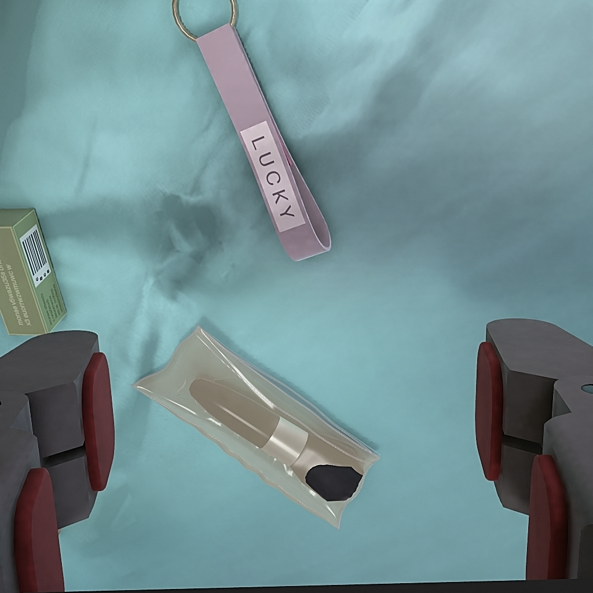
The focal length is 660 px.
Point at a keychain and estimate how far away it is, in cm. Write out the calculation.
Location: (233, 64)
Edge pixels: (213, 30), (306, 258)
Size in pixels = sqrt((306 - 213)^2 + (258 - 30)^2) = 246 px
Actual size: about 9.3 cm
Distance = focal length * actual size / size in pixels = 660 * 9.3 / 246 = 25.0 cm
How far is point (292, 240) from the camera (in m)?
0.267
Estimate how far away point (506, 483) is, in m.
0.154
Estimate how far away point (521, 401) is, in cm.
14.7
